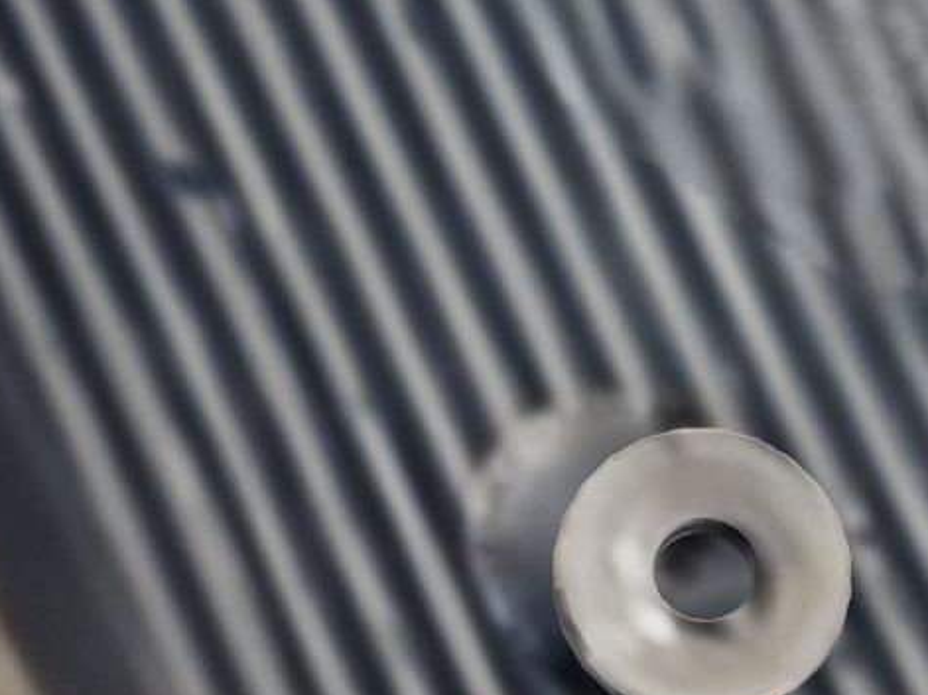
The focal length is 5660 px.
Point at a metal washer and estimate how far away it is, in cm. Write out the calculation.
Location: (816, 583)
Edges: (553, 576), (851, 576)
Span in pixels = 851 - 553 = 298 px
True span ≈ 2.1 cm
Distance = focal length × true span / span in pixels = 5660 × 2.1 / 298 = 39.9 cm
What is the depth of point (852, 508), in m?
0.42
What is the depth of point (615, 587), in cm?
40.7
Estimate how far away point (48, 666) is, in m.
0.41
